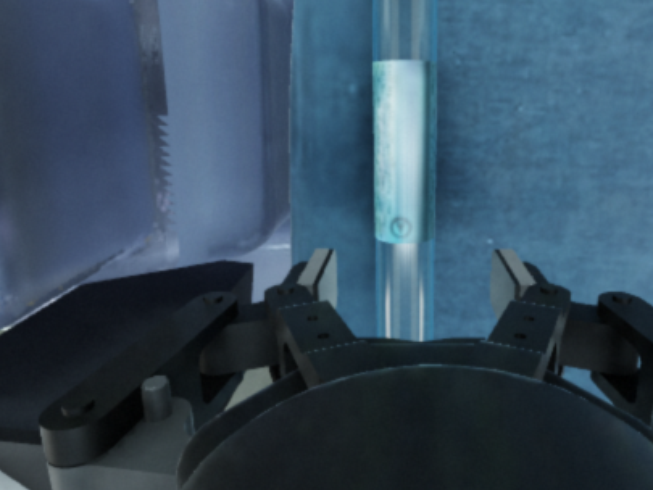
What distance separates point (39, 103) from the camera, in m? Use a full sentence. The z-distance from the camera to point (39, 103) is 0.295 meters.
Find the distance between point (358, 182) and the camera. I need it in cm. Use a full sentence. Point (358, 182) appears at a camera distance of 25.2 centimeters.
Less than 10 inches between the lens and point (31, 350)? no
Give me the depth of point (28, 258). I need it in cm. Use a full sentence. In this image, the depth of point (28, 258) is roughly 29.5 centimeters.
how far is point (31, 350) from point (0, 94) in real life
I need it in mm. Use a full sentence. Measured in 3D, the distance from point (0, 94) to point (31, 350) is 233 millimeters.
